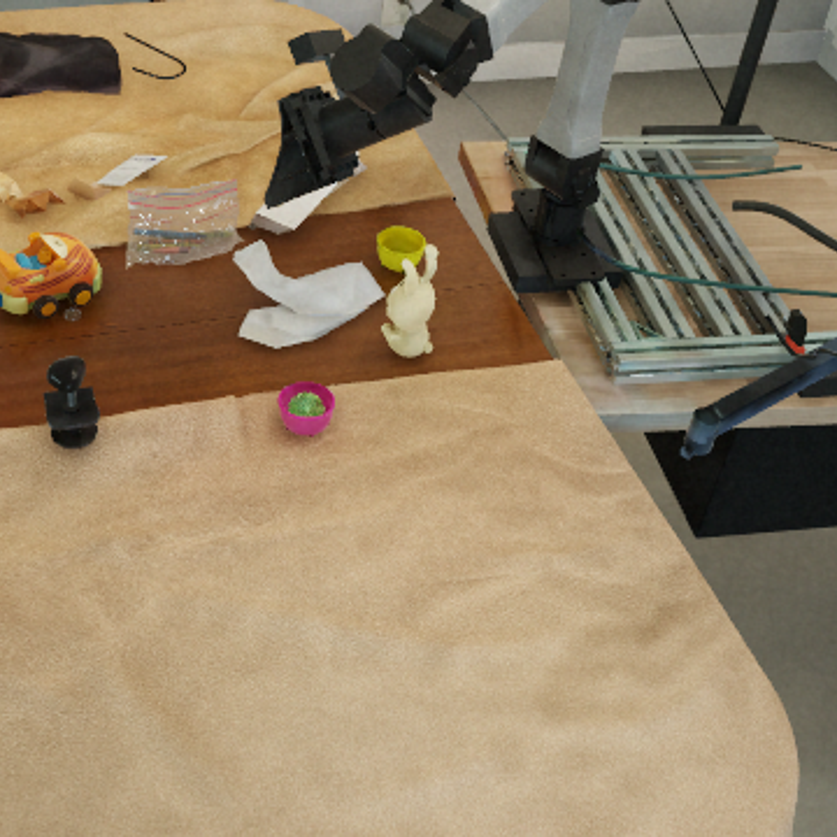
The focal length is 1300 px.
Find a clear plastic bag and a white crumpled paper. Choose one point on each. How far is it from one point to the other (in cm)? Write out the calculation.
Clear plastic bag: pixel (152, 231), depth ≈ 154.6 cm
White crumpled paper: pixel (333, 305), depth ≈ 150.6 cm
Difference across the image ≈ 23.6 cm
Depth difference = 154.6 − 150.6 = 4.0 cm
Distance = √(difference across the image² + depth difference²) = √(23.6² + 4.0²) = 23.9 cm
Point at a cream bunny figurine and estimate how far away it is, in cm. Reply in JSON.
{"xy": [401, 301], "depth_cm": 140.6}
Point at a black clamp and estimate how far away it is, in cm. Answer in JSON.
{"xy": [63, 408], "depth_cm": 125.1}
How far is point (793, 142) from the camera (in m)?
2.017
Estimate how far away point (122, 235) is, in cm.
157.9
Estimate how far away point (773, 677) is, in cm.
212.2
